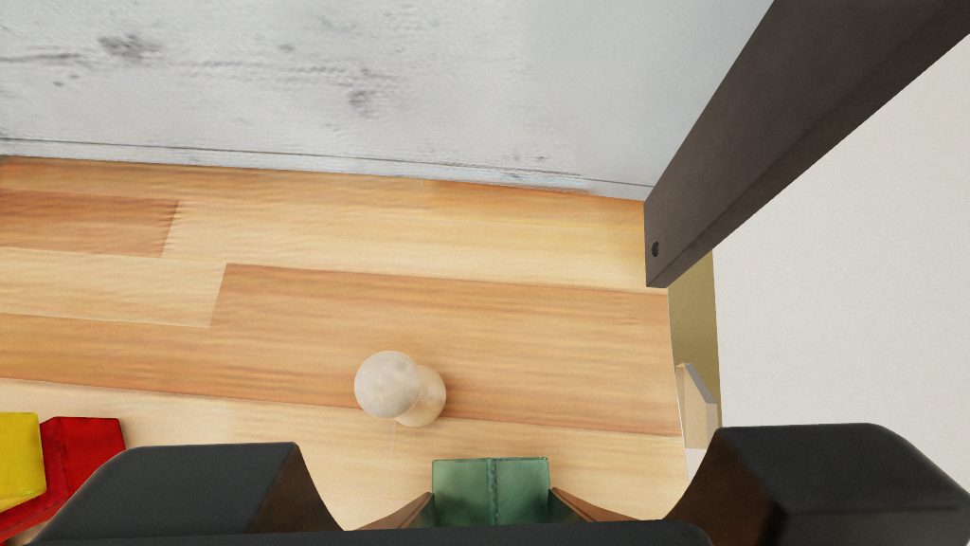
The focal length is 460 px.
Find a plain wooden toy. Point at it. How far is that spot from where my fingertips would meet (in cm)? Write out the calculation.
Where the fingertips would meet: pixel (488, 501), depth ≈ 15.0 cm
Plain wooden toy: pixel (405, 380), depth ≈ 13.4 cm
Forward = object depth - fingertip depth = 13.4 - 15.0 = -1.6 cm
Right of the fingertips ≈ -2.4 cm
Down from the fingertips ≈ -4.3 cm
Distance = √(forward² + right² + down²) = √((-1.6)² + (-2.4)² + (-4.3)²) = 5.2 cm
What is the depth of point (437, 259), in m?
0.208
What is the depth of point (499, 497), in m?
0.137
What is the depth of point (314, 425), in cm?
18.7
